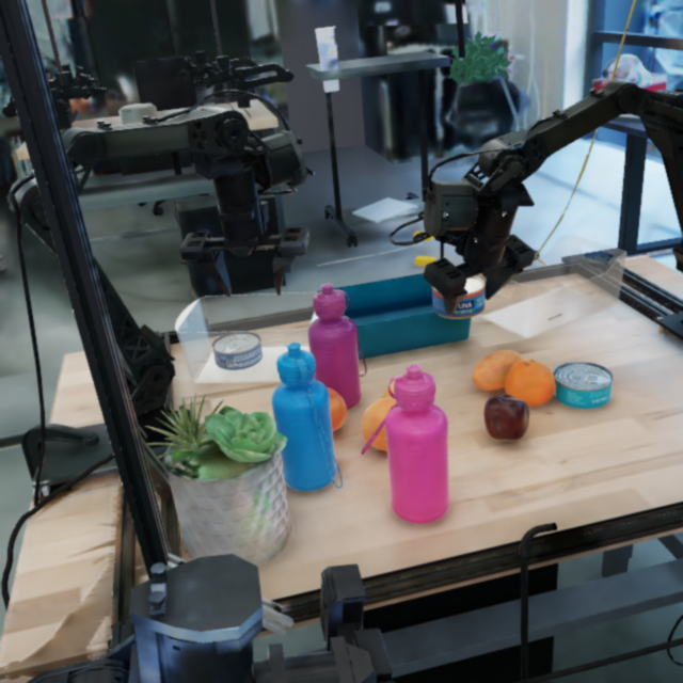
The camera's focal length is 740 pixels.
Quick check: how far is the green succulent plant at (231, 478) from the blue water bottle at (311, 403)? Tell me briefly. roughly 157mm
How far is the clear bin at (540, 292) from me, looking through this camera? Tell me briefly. Its depth is about 1260mm.
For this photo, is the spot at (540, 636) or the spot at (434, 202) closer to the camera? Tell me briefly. The spot at (434, 202) is in front.
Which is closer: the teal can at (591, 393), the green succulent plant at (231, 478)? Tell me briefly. The green succulent plant, by the look of it.
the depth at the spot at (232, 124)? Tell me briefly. Depth: 955mm.
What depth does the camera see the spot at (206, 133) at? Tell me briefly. 947mm from the camera.
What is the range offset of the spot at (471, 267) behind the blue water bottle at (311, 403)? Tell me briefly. It's 219mm deeper.
